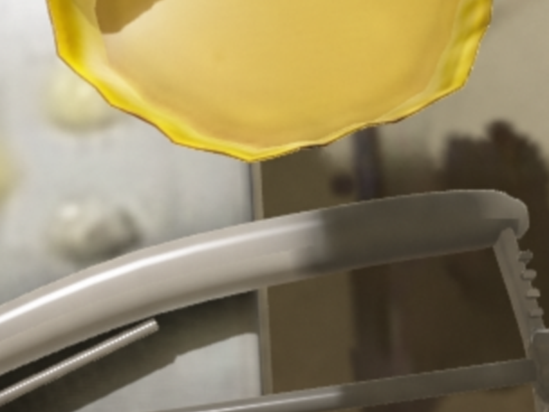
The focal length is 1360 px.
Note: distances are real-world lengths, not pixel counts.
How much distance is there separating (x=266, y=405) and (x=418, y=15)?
91 millimetres

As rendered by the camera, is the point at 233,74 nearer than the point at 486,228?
Yes

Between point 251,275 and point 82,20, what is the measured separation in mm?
93

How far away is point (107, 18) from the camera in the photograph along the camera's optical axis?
0.420 feet

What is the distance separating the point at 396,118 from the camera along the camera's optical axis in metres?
0.12

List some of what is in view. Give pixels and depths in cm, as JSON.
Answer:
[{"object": "silver metal batter scoop", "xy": [369, 235], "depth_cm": 21.3}]

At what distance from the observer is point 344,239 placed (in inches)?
8.40

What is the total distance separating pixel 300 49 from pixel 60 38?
0.072 ft

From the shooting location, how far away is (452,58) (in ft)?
0.40

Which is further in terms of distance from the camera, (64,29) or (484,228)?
(484,228)

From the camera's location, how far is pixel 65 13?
0.406 feet

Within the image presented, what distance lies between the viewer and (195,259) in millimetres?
213

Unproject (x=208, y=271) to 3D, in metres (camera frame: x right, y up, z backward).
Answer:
(-0.010, -0.010, -0.212)

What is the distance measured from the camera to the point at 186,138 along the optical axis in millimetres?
120

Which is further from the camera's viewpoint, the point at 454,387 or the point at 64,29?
the point at 454,387

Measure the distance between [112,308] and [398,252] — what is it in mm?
45

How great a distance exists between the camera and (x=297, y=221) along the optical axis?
214mm

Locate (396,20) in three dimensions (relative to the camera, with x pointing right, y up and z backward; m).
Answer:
(0.011, 0.017, -0.126)
